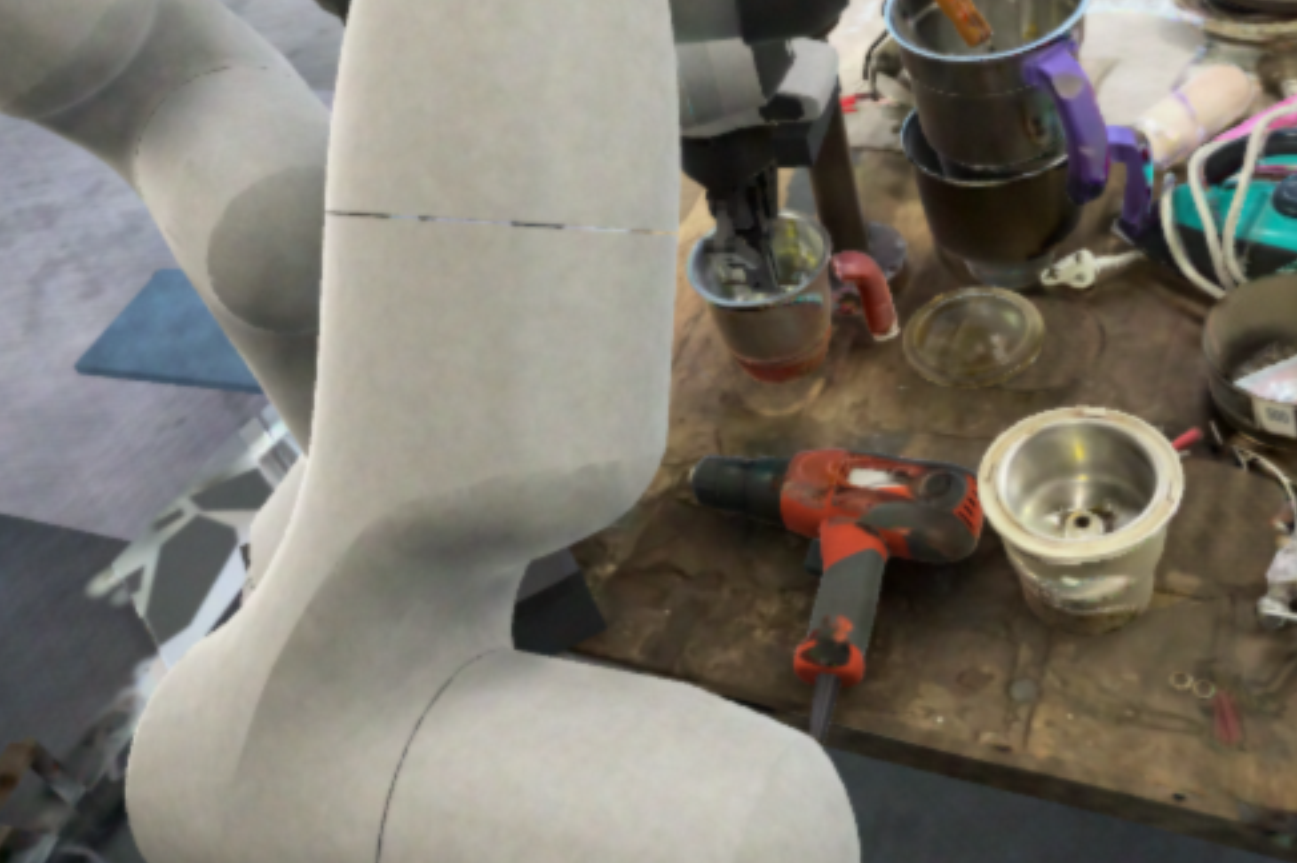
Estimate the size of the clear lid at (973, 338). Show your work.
True size ~ 10.9 cm
Endpoints: (903, 338), (1043, 338)
Size in the image = 1043 - 903 = 140 px
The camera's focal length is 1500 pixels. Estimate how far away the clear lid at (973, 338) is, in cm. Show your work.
Distance = focal length * true size / size in the image = 1500 * 10.9 / 140 = 116.8 cm
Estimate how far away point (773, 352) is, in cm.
117.0
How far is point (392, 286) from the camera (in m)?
0.428
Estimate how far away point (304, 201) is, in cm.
72.3
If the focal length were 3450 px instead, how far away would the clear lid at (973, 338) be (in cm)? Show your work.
Distance = focal length * true size / size in the image = 3450 * 10.9 / 140 = 268.6 cm
